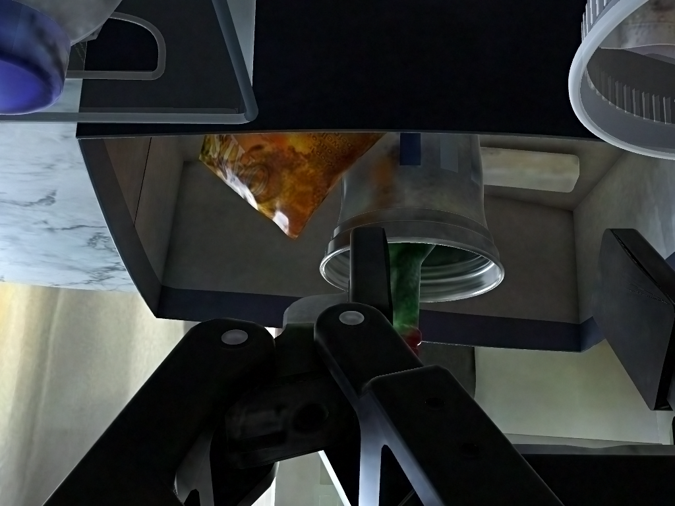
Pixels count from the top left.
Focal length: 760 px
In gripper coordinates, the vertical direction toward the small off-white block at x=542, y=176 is down.
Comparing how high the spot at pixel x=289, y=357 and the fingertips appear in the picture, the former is lower.
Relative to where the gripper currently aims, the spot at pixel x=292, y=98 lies 4.9 cm to the left and 0.6 cm up.
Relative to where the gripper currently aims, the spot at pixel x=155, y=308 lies 15.6 cm to the left and 18.4 cm down.
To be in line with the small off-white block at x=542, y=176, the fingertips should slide 10.6 cm to the right.
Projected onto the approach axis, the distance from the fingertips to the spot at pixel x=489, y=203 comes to 38.9 cm.
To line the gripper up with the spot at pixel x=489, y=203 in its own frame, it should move 8.5 cm to the right and 14.2 cm down.
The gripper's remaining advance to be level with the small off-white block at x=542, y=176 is 33.0 cm.
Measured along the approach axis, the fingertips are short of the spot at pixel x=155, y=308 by 30.1 cm.
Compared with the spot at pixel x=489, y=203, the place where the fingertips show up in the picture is lower.
